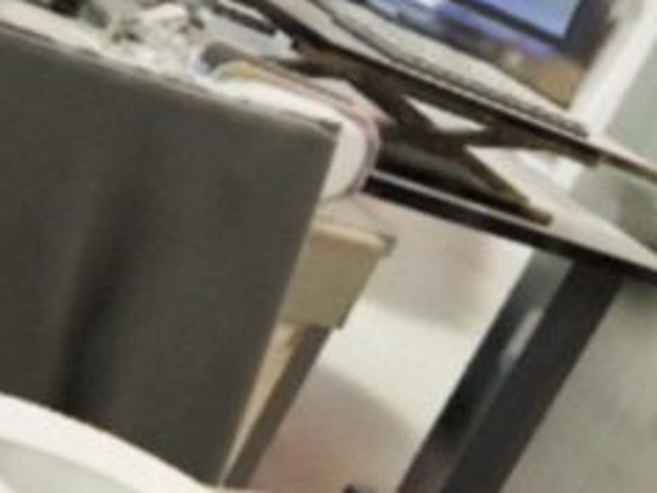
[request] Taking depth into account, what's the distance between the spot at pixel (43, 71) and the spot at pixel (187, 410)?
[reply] about 292 mm
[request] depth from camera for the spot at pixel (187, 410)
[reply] about 1146 mm
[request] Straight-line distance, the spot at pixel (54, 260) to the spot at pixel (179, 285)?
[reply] about 97 mm
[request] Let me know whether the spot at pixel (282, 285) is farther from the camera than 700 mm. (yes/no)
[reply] yes
